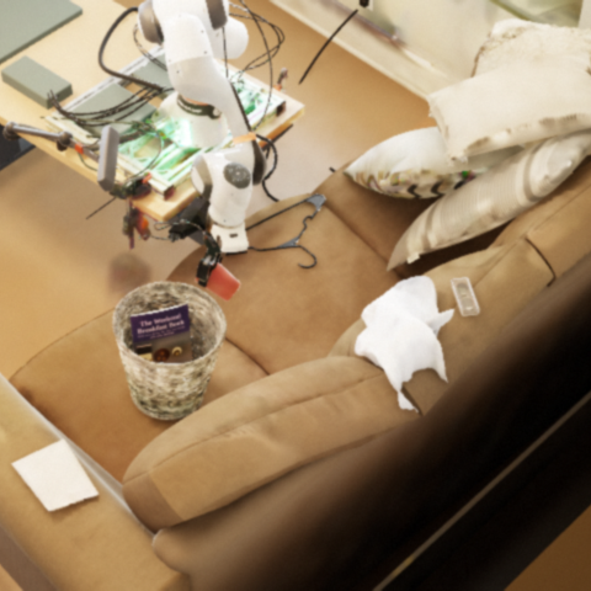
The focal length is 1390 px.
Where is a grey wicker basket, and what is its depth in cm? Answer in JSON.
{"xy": [174, 384], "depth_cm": 340.5}
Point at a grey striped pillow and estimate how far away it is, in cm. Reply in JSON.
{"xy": [427, 234], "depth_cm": 386.0}
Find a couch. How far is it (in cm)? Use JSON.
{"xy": [205, 477], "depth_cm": 291.0}
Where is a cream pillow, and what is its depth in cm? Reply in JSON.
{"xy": [558, 89], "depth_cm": 375.5}
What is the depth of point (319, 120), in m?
5.11
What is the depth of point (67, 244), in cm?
465.3
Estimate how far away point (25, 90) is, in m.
4.01
